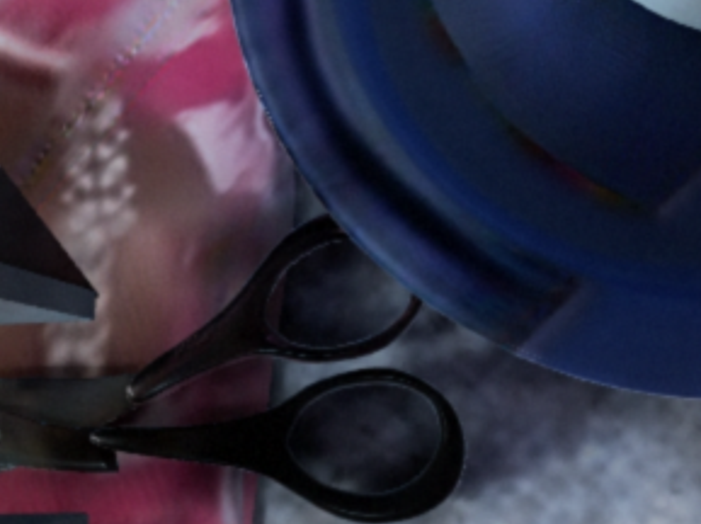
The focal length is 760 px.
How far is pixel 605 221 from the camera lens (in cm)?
17.0

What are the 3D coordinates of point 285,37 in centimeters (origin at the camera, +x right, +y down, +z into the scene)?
(-1.3, -4.7, 16.2)

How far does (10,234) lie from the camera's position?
0.441 ft

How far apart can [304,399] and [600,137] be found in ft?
0.294

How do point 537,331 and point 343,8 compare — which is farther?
point 343,8

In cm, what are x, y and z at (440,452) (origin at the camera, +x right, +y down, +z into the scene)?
(1.9, 4.0, 15.9)

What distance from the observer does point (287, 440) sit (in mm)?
163

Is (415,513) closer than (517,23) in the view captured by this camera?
Yes

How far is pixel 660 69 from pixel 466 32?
0.046 metres

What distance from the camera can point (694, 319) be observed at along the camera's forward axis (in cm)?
14.8

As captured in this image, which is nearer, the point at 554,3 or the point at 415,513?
the point at 415,513

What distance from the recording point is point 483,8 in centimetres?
18.2

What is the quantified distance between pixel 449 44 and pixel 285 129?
0.164 ft

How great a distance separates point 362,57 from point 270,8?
22mm

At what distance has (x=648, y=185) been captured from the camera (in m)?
0.172

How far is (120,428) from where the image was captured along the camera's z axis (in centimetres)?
16.3

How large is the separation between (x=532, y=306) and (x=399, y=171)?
39 mm

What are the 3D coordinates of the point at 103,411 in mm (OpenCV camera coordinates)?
(-54, 33, 168)

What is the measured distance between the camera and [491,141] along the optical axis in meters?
0.175

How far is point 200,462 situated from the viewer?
6.32 inches

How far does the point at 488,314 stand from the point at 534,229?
2.9 cm
